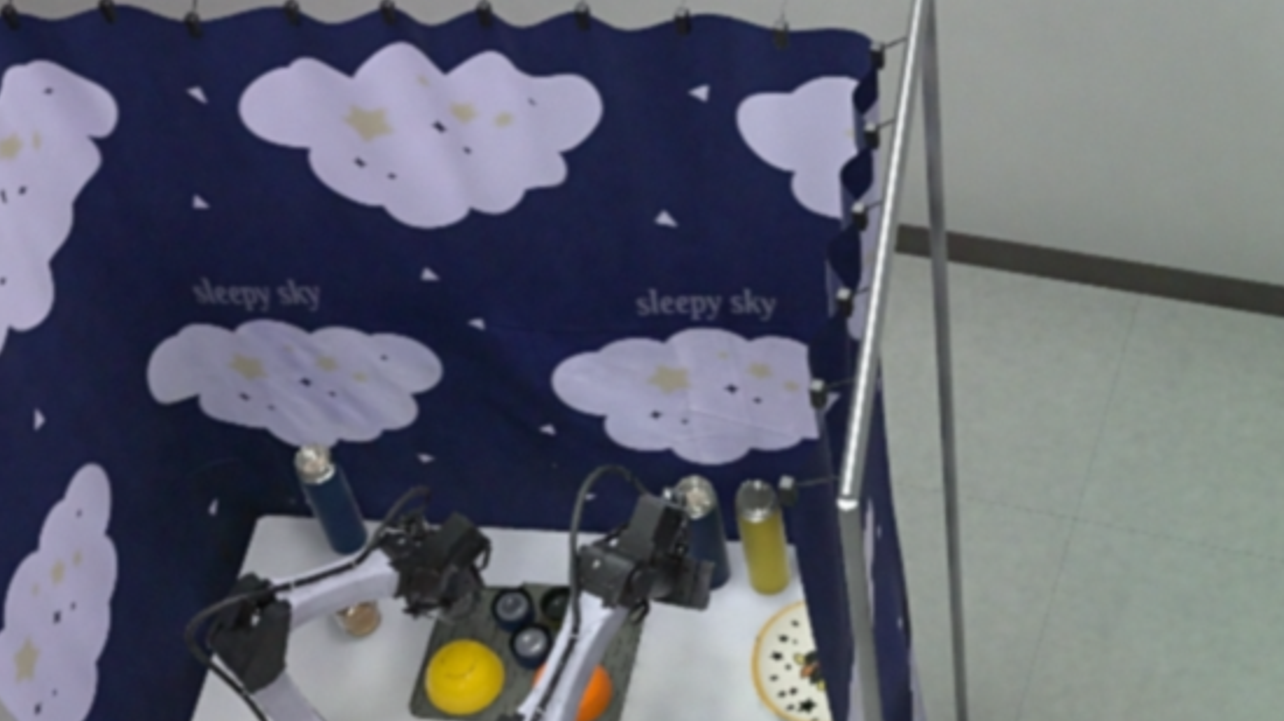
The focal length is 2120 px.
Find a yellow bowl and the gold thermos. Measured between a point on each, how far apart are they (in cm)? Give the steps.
Yellow bowl: at (472, 687), depth ≈ 310.0 cm
Gold thermos: at (764, 542), depth ≈ 307.0 cm
Difference across the image ≈ 47.5 cm
Depth difference = 310.0 − 307.0 = 3.0 cm
Total distance = √(difference across the image² + depth difference²) = √(47.5² + 3.0²) = 47.6 cm
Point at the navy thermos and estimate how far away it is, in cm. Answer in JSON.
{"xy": [335, 512], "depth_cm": 323.6}
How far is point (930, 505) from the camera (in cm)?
414.8
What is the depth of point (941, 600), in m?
4.014
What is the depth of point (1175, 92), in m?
3.939
